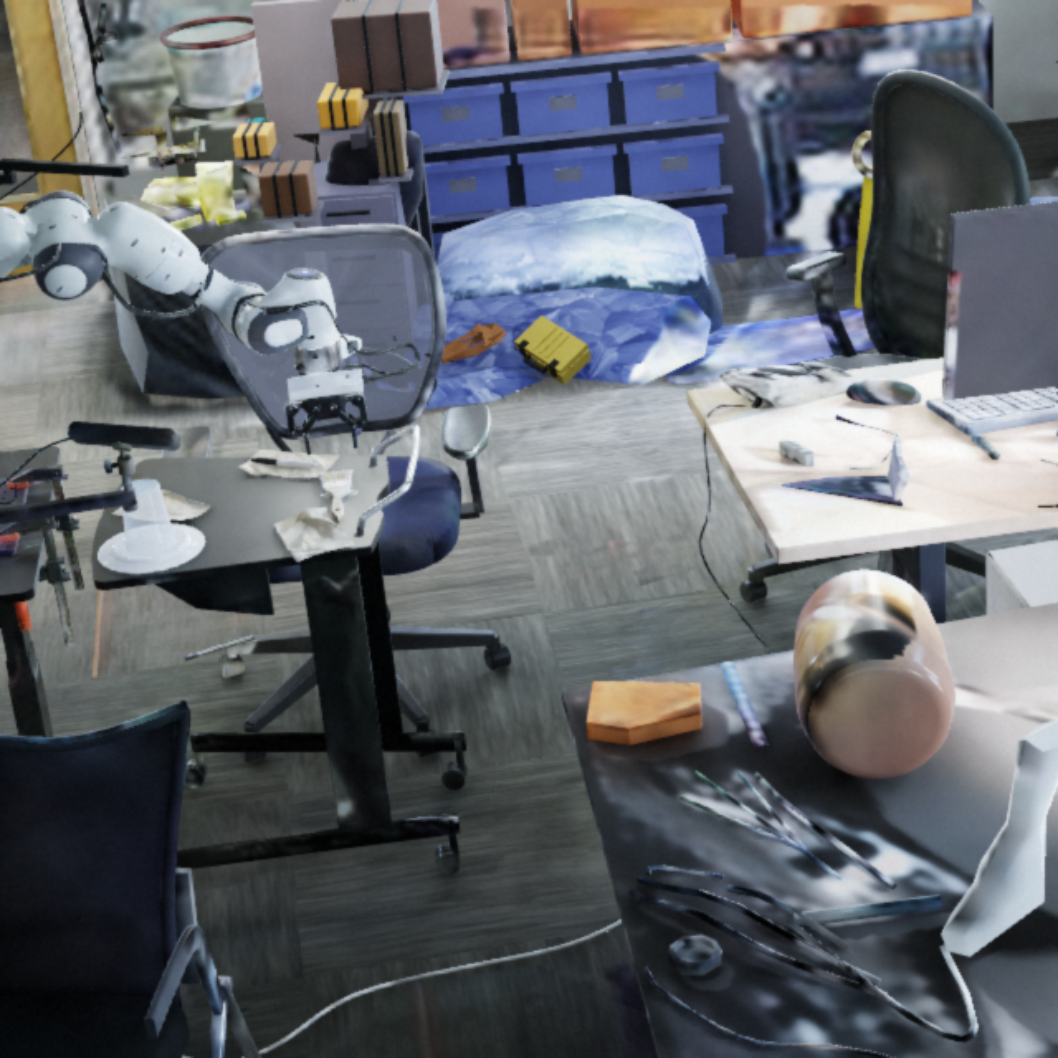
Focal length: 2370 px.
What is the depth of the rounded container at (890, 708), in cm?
353.2
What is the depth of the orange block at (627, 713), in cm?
376.7
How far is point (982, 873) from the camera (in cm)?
313.6
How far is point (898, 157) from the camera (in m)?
5.199
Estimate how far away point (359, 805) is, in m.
4.406
